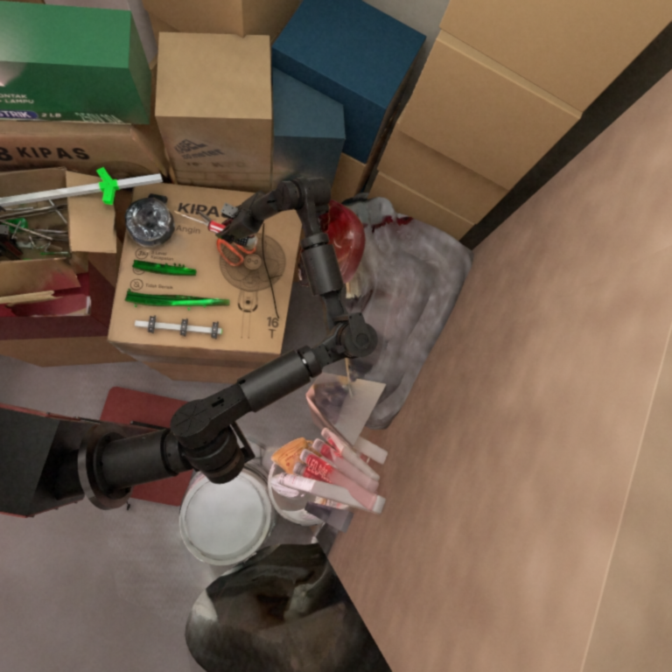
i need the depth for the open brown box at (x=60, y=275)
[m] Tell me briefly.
Its depth is about 1.28 m.
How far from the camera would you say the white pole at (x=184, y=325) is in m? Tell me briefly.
Roughly 1.33 m from the viewpoint.
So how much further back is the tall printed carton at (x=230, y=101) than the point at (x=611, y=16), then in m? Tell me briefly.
My estimate is 0.34 m.
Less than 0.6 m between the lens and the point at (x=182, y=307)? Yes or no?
no
